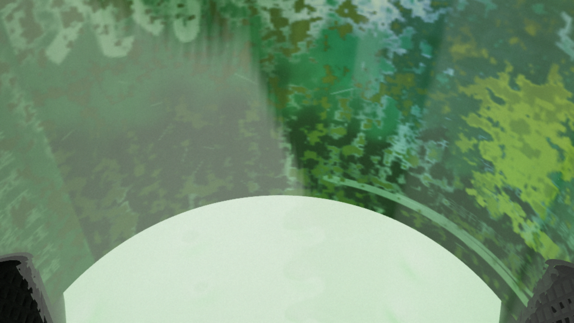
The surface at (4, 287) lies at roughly 0.05 m from the camera.
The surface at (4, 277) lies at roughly 0.05 m from the camera.
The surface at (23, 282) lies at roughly 0.06 m from the camera.
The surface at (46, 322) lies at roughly 0.06 m from the camera.
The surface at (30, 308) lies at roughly 0.06 m from the camera.
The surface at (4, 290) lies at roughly 0.05 m from the camera.
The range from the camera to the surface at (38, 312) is 0.06 m.
